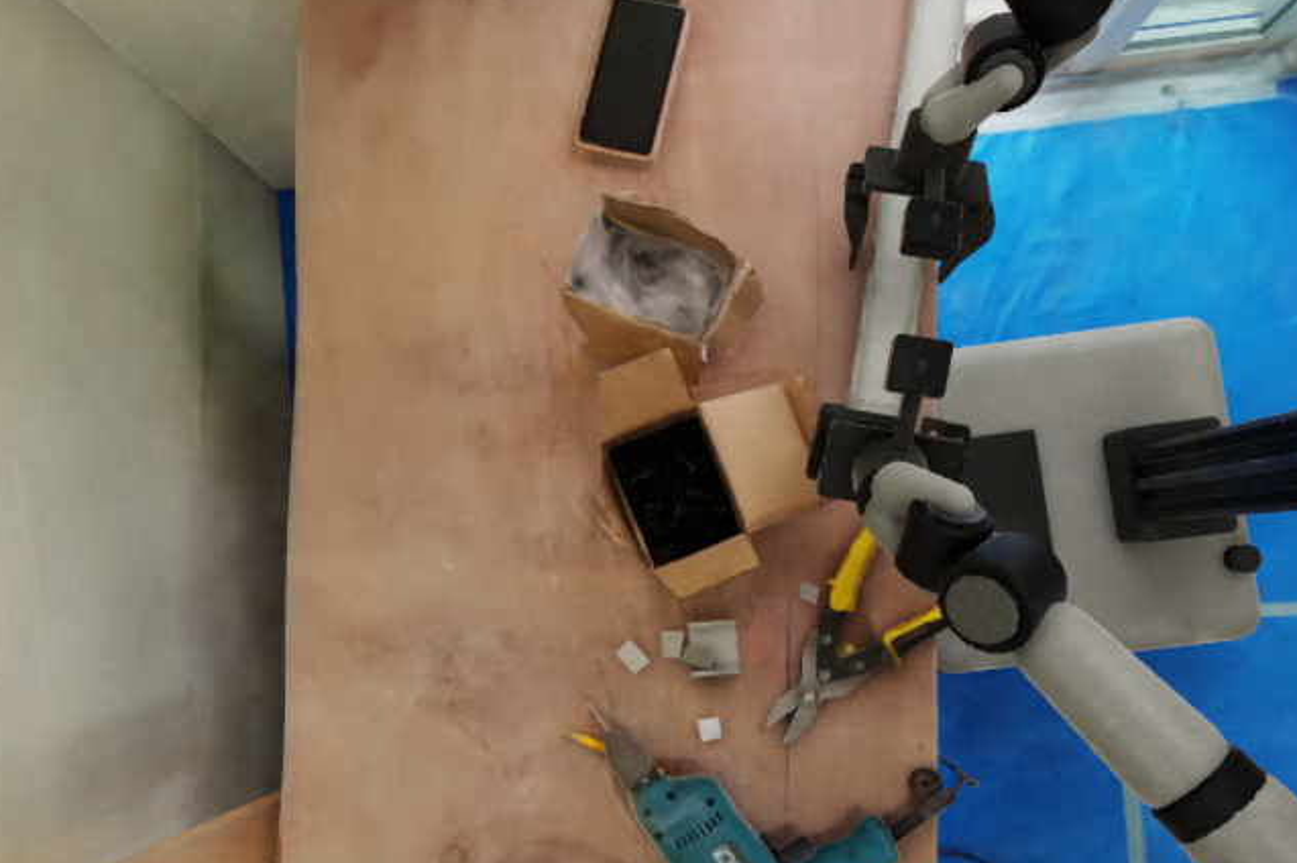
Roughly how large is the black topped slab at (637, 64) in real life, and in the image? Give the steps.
Real span: about 16.0 cm
Opposite edges: (613, 160), (653, 2)
Apparent span = sqrt((653 - 613)^2 + (160 - 2)^2) = 163 px
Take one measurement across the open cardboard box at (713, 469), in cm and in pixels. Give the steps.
Real span: about 19.9 cm
Opposite edges: (667, 348), (751, 569)
Apparent span = sqrt((751 - 667)^2 + (569 - 348)^2) = 236 px
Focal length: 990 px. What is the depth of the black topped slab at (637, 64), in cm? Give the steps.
Depth = focal length * real span / apparent span = 990 * 16.0 / 163 = 97.2 cm
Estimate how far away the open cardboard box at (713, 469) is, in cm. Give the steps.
Depth = focal length * real span / apparent span = 990 * 19.9 / 236 = 83.5 cm
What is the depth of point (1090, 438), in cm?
141.9
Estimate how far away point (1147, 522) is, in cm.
132.5
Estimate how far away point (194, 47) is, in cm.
124.5
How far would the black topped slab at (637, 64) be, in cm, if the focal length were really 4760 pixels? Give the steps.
Depth = focal length * real span / apparent span = 4760 * 16.0 / 163 = 467.2 cm
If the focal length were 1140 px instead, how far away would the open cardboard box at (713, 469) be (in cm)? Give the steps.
Depth = focal length * real span / apparent span = 1140 * 19.9 / 236 = 96.1 cm
